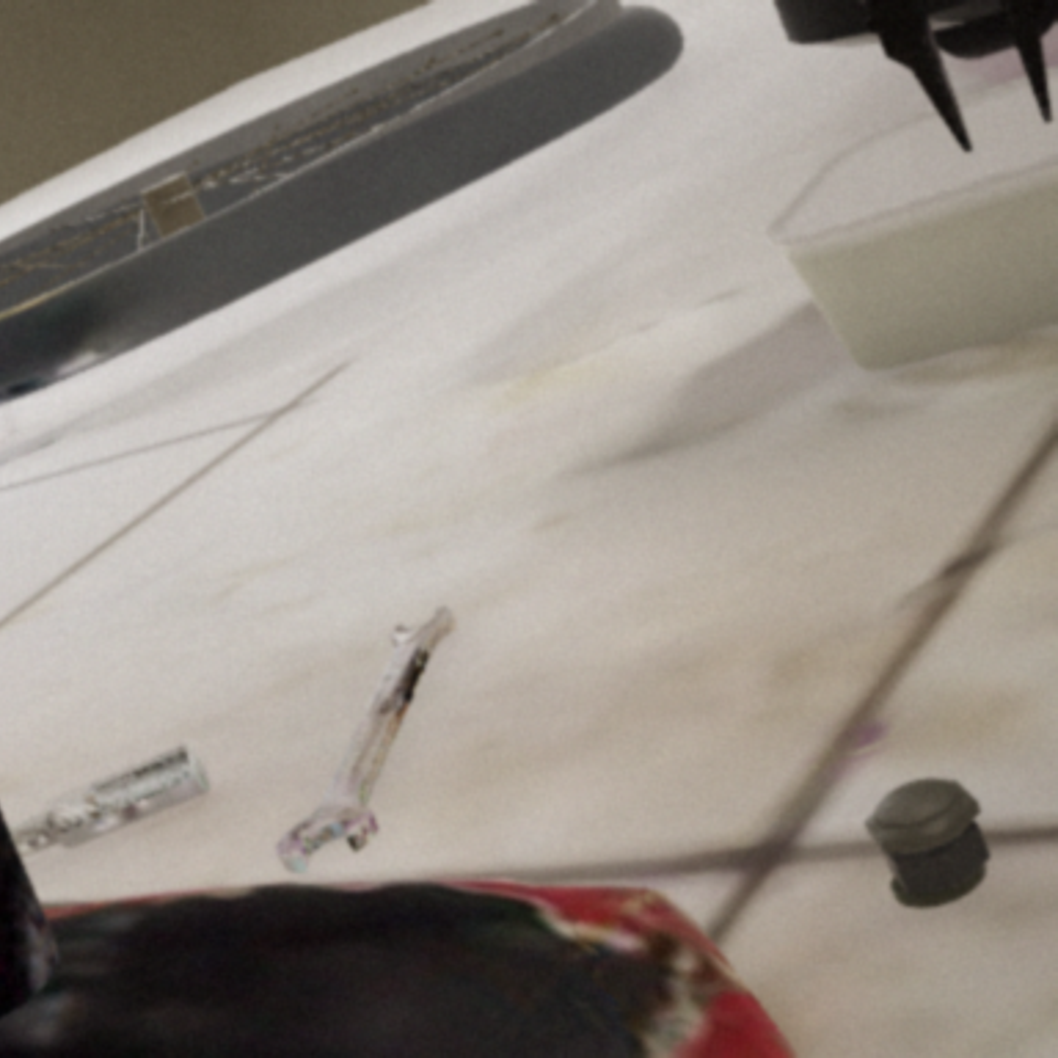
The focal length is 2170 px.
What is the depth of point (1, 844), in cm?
28.6
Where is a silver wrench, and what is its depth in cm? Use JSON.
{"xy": [378, 720], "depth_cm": 54.4}
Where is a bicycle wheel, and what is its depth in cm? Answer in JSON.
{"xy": [389, 139], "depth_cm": 127.8}
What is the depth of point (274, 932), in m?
0.312
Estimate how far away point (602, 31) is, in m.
1.433
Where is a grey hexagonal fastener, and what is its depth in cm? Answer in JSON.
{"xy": [938, 816], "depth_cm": 35.4}
